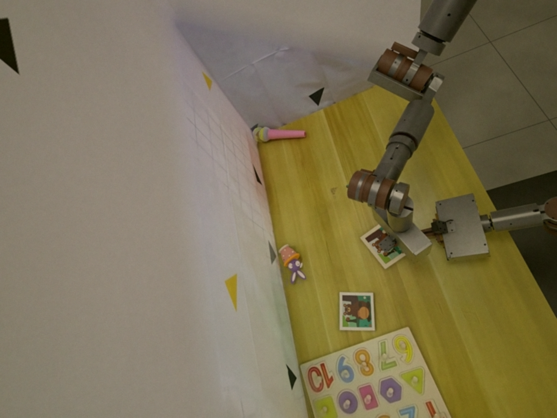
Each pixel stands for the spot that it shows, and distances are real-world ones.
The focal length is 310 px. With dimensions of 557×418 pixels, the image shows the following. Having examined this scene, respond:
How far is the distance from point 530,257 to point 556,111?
963 mm

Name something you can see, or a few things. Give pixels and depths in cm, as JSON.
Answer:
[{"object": "bear picture card", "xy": [353, 315], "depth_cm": 79.6}, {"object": "purple hexagon", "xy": [387, 391], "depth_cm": 70.5}, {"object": "red number", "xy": [323, 380], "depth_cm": 76.0}, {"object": "pink rectangle", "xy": [366, 399], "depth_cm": 71.4}, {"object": "number peg puzzle", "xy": [428, 395], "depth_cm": 67.7}, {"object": "pink toy microphone", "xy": [263, 135], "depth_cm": 108.4}]

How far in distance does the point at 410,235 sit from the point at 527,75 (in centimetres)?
160.8

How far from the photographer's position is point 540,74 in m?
1.604

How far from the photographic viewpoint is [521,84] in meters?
1.620

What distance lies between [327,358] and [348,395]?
0.296 ft

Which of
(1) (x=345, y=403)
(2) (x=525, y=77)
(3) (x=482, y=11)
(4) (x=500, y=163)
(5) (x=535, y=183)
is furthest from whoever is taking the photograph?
(3) (x=482, y=11)

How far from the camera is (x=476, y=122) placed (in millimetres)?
1629

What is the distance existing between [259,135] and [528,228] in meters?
0.974

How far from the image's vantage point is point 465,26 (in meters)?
1.872

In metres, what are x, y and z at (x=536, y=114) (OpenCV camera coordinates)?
(1.283, -0.469, 1.536)

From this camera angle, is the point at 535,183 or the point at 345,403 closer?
the point at 345,403

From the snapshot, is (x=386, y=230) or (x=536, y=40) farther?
(x=536, y=40)

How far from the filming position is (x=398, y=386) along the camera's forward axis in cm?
70.2

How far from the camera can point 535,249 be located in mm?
1017

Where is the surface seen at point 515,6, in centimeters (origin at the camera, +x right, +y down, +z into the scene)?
(138.4, -118.5, 180.6)

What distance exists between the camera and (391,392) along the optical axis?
693 millimetres

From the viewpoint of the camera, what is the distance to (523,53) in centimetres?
167.8
